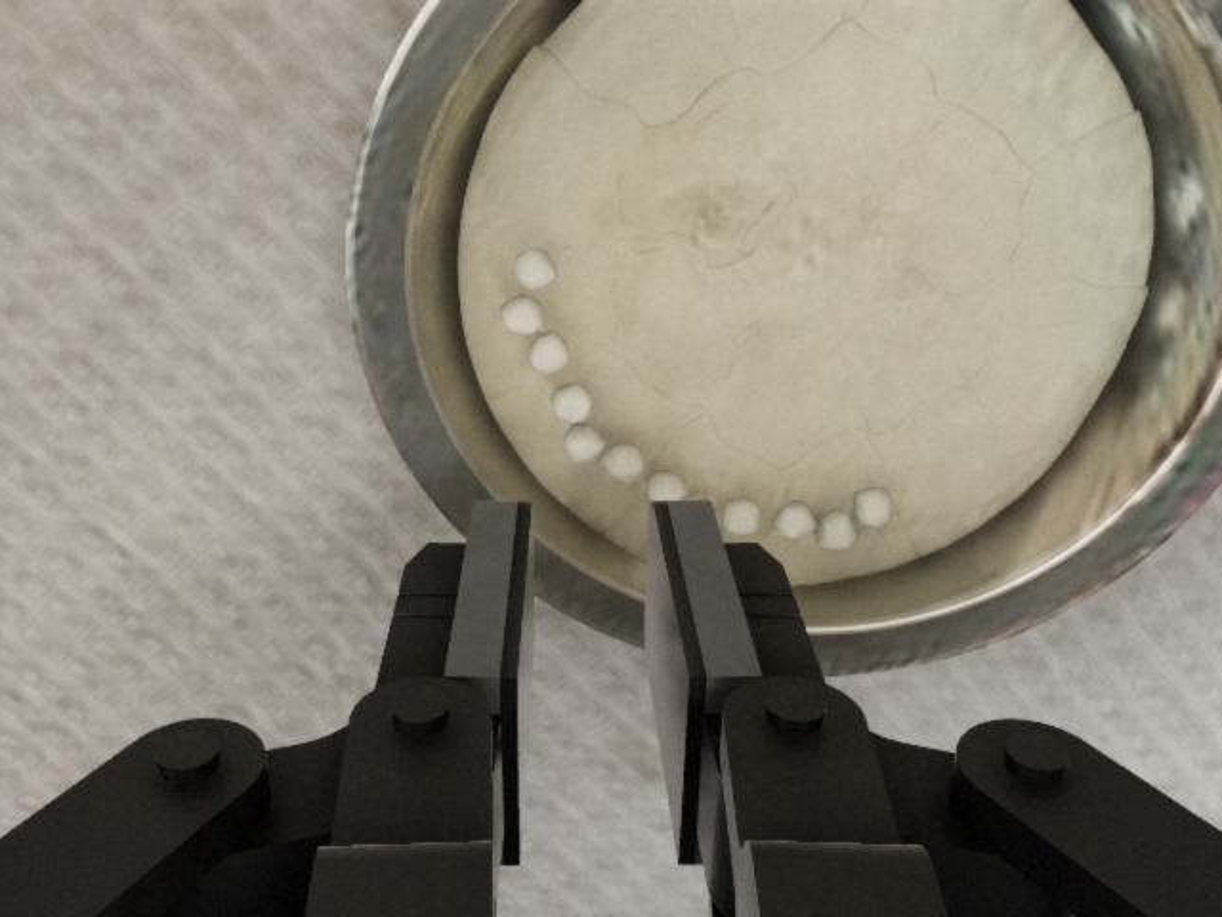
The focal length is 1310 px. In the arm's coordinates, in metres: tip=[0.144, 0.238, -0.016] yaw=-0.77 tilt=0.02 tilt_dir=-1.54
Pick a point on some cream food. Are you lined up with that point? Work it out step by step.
Cream food: at (831, 270)
Going straight down, the gripper lands at: (575, 387)
Error right in the image ≈ 0.039 m
Error up in the image ≈ 0.017 m
Image right, in the arm's axes = (cos(yaw), sin(yaw)) = (cos(-0.77), sin(-0.77)) = (0.718, -0.696)
Image up, in the arm's axes = (-sin(yaw), cos(yaw)) = (0.696, 0.718)
Move = error right * image right + error up * image up = 0.039 * (0.718, -0.696) + 0.017 * (0.696, 0.718) = (0.040, -0.015) m
New position = tip + move = (0.144, 0.238) + (0.040, -0.015) = (0.184, 0.223) m
Length of the move = sqrt(0.040^2 + (-0.015)^2) = 0.043 m
Lined up (within 0.02 m)? 0.043 >= 0.02, so no
